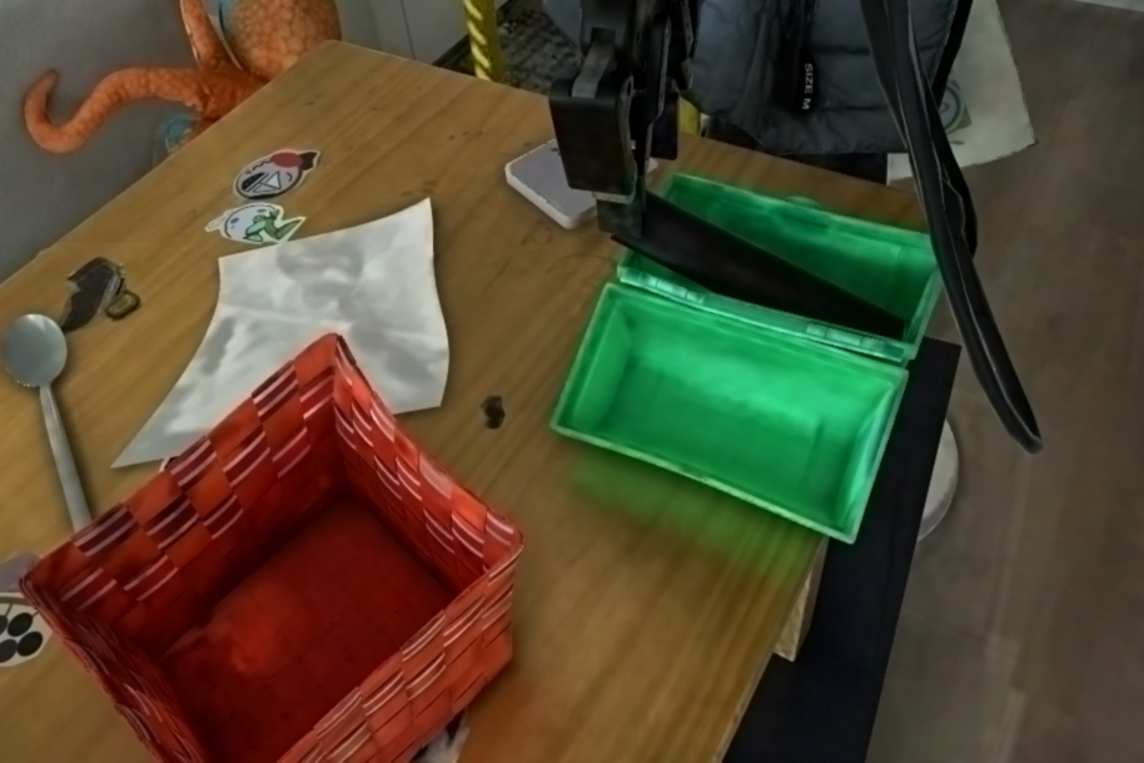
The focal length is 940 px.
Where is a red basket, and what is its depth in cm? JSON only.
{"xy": [288, 530], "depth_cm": 43.6}
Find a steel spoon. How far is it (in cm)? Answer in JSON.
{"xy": [40, 345], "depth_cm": 54.7}
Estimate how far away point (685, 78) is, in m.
0.44
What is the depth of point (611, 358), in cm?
46.2
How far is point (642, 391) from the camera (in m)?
0.46
